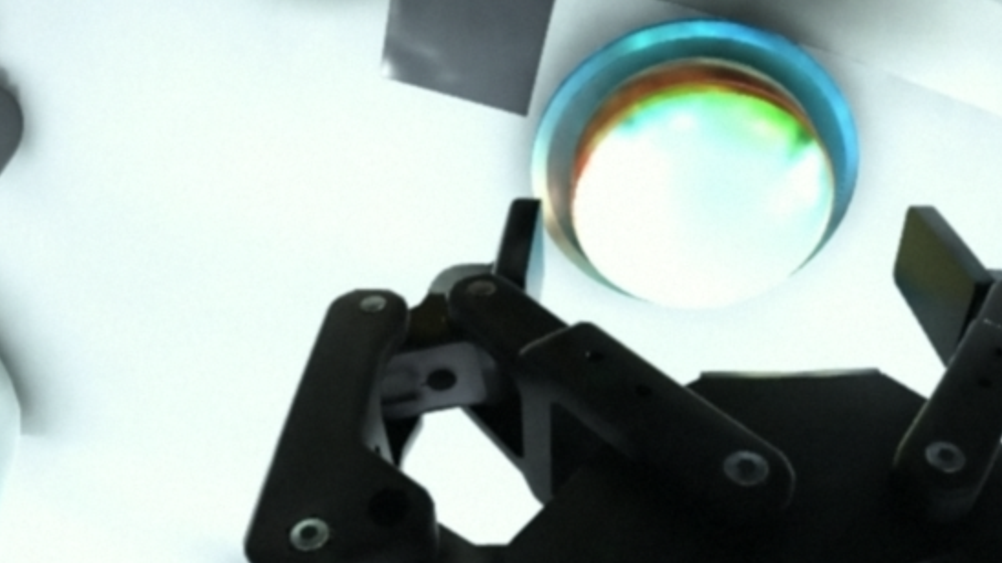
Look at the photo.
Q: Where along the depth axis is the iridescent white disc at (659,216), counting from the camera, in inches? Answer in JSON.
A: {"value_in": 7.1}
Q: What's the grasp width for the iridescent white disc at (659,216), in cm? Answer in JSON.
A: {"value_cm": 7.1}
